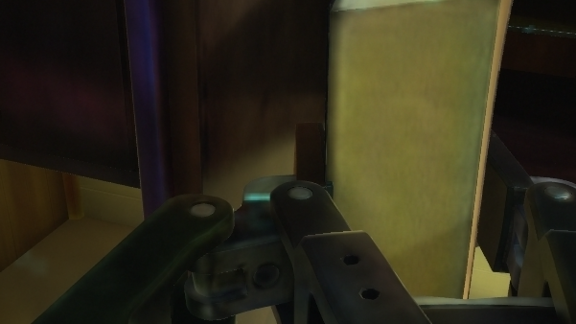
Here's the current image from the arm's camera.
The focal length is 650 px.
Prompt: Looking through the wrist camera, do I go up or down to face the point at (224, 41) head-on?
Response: up

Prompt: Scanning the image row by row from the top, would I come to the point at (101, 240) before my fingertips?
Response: nope

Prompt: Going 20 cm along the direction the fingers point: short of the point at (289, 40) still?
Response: nope

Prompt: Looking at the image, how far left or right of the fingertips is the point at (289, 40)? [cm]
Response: left: 2.4

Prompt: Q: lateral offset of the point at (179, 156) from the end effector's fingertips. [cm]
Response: left: 5.8

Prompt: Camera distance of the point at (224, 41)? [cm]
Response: 19.0

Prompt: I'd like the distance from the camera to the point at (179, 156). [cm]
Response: 19.6

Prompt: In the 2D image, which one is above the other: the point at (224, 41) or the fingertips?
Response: the point at (224, 41)

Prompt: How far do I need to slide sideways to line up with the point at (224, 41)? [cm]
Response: left: 4.4

